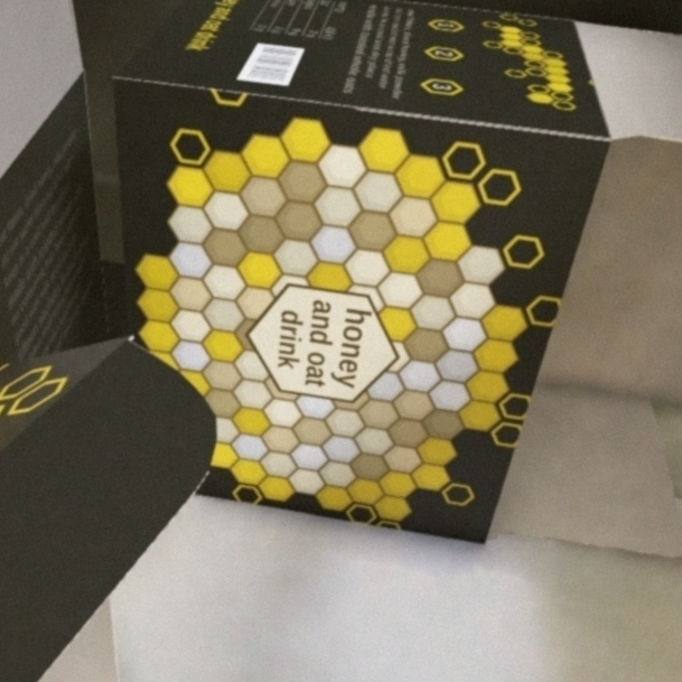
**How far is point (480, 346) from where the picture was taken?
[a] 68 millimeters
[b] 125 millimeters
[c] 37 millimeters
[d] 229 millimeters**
d

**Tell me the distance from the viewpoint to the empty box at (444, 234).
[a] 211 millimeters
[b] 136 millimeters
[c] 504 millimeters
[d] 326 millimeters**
a

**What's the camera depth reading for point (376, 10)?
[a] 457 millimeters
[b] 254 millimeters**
b

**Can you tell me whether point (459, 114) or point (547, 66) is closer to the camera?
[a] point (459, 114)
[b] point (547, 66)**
a

